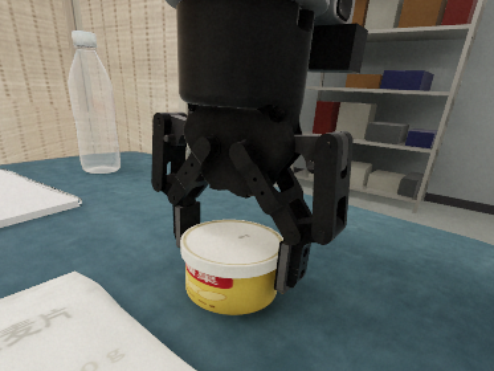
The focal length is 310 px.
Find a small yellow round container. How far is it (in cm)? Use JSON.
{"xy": [232, 301], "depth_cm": 20.3}
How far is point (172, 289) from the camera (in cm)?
23.2
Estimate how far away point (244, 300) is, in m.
0.20
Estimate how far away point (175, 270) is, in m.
0.26
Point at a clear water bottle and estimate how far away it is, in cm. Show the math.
Pixel: (98, 154)
Edge pixels: (73, 112), (115, 105)
Span in pixels = √((115 − 73)² + (112 − 105)²) = 43 px
Physical span ≈ 6.3 cm
Depth = focal length × physical span ÷ span in pixels = 310 × 6.3 ÷ 43 = 45.4 cm
